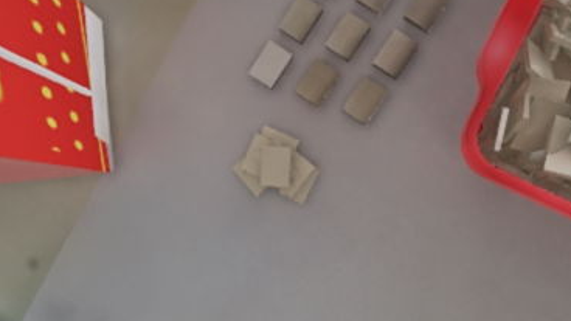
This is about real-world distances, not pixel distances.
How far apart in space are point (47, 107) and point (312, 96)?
0.304 m

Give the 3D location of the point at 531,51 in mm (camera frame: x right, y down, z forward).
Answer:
(237, -97, 339)

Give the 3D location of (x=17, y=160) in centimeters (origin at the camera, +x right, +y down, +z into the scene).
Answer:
(-26.2, 1.0, 40.3)

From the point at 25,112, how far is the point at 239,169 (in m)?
0.232

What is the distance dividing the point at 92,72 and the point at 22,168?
156 millimetres

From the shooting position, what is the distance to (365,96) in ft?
1.594

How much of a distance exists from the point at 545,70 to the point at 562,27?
37 millimetres

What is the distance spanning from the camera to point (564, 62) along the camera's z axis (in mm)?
352

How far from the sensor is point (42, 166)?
0.449 meters

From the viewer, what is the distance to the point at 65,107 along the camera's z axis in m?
0.476

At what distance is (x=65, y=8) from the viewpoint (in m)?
0.511

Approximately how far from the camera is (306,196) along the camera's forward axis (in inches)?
19.15

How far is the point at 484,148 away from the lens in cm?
37.2

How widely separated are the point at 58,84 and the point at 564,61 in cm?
54.9

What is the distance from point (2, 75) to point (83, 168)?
0.126 metres

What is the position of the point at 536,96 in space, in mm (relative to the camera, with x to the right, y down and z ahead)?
(233, -53, 321)

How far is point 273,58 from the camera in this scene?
0.516 metres

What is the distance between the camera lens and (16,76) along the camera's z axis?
0.417 metres
